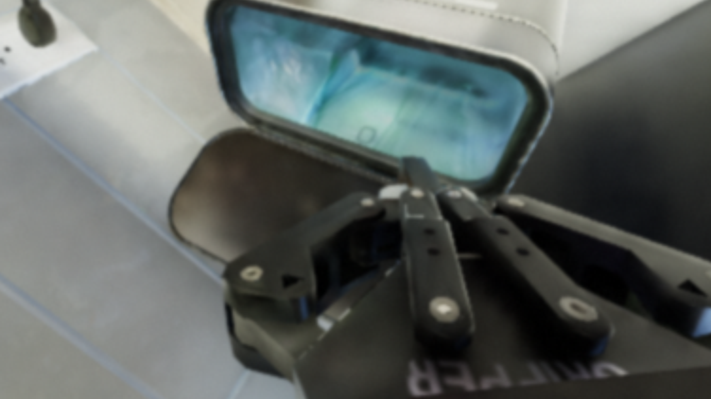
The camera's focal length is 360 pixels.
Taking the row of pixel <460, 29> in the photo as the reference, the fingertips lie below it.
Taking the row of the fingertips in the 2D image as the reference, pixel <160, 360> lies below it.
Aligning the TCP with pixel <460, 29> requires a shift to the right.
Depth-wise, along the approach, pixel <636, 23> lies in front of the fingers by 197 millimetres.
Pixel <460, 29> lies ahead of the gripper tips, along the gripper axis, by 65 millimetres.
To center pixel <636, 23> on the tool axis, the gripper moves 231 millimetres to the right and 63 millimetres up.
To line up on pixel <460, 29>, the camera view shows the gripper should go up.
